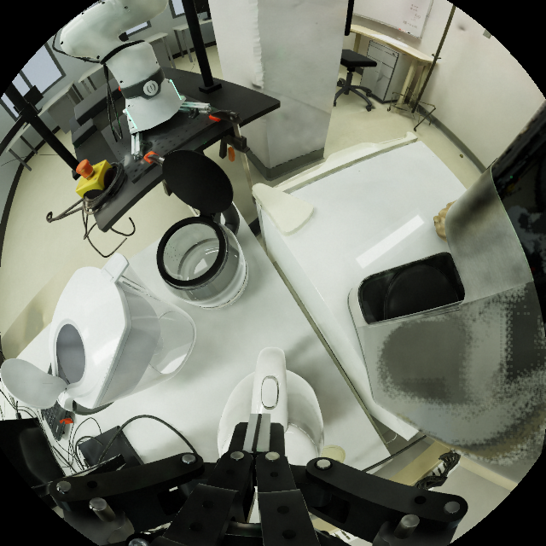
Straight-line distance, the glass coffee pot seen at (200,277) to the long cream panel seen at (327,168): 30.9 centimeters.
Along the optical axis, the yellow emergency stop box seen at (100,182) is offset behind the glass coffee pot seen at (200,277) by 8.3 centimeters.
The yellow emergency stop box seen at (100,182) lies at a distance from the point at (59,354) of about 40.3 centimeters.
